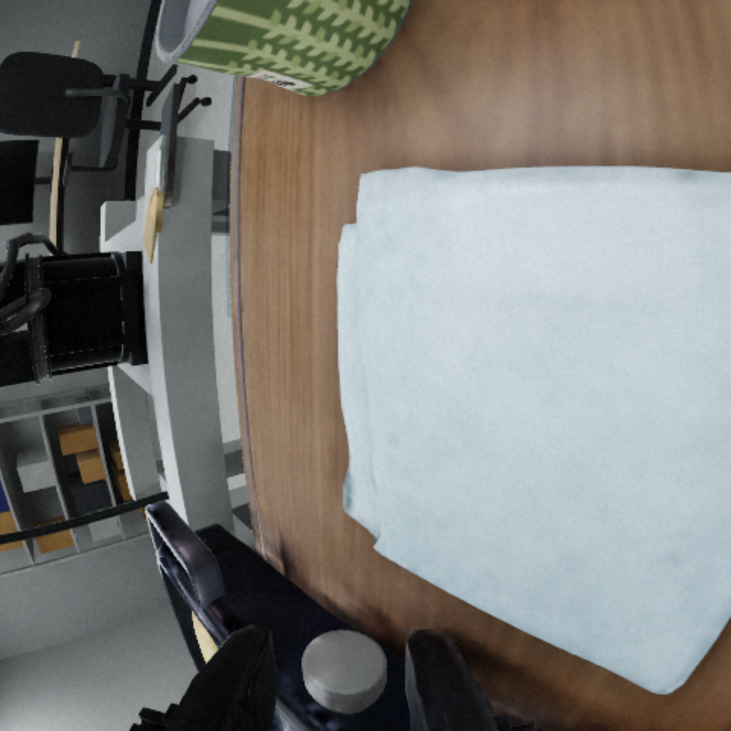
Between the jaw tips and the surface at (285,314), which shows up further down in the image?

the jaw tips

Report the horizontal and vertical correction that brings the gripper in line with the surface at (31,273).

22.1 centimeters to the left, 14.7 centimeters up

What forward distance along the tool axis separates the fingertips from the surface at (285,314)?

4.2 centimeters

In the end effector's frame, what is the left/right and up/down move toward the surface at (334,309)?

0.2 centimeters to the left, 10.6 centimeters up

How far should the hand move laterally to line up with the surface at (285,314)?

2.1 centimeters to the left

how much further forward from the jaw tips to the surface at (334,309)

2.3 centimeters

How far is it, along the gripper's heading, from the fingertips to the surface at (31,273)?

11.2 centimeters

